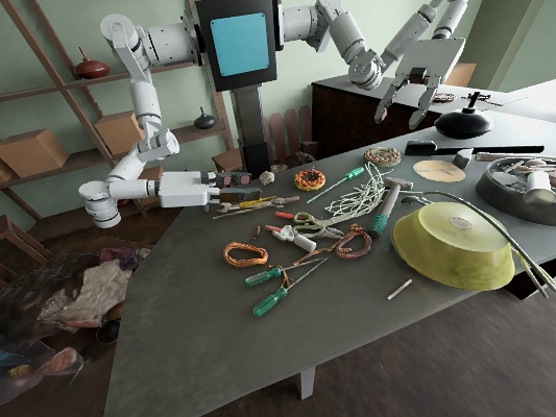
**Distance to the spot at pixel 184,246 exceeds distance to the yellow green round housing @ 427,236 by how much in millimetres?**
141 mm

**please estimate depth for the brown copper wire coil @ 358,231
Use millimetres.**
584 mm

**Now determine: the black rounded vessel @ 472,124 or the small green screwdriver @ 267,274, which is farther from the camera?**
the black rounded vessel

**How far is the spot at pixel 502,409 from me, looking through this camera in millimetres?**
873 mm

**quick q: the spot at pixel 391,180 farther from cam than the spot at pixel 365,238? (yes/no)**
yes

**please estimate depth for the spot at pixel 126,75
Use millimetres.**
1302 mm

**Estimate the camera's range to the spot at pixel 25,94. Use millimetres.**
1151 mm

